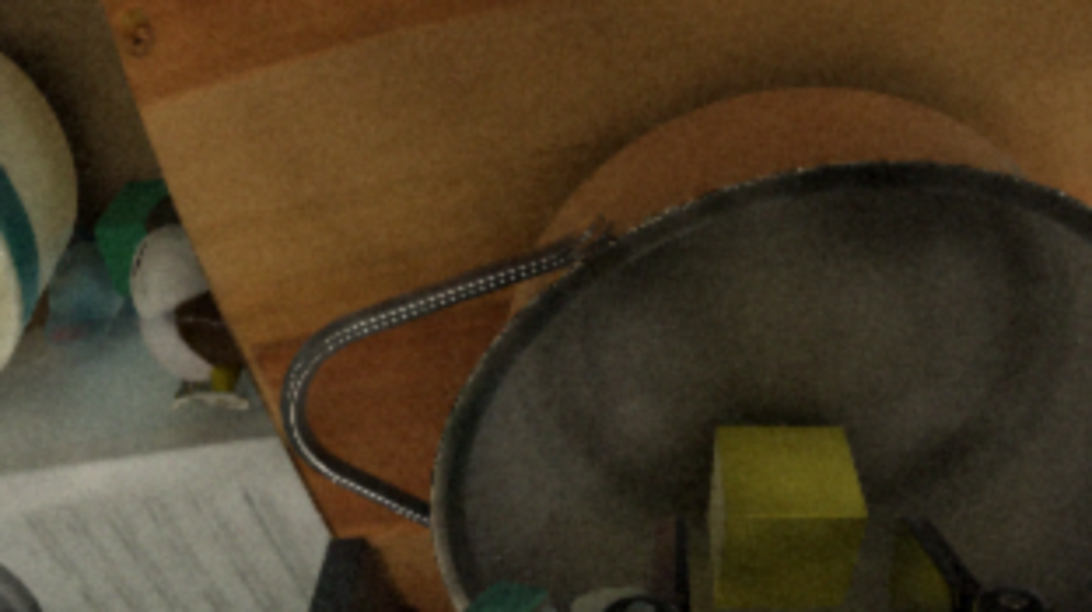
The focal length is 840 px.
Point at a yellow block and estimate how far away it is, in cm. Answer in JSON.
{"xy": [789, 512], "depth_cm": 16.4}
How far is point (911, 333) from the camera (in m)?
0.174
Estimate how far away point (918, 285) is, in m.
0.166
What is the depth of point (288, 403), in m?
0.111
